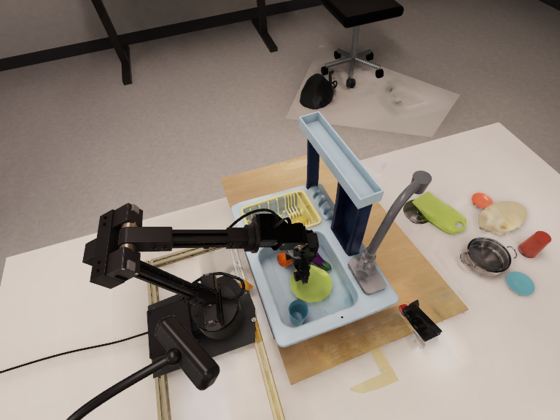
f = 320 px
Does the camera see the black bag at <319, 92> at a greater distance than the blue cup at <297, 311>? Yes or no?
yes
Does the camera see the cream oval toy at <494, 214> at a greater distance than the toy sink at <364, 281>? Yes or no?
yes
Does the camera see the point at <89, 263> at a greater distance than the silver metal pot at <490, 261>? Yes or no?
no
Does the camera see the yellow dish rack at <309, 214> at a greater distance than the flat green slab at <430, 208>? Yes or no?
no
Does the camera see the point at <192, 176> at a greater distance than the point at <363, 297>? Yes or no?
yes
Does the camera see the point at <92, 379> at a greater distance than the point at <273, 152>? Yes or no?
no
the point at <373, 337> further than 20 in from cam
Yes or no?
yes
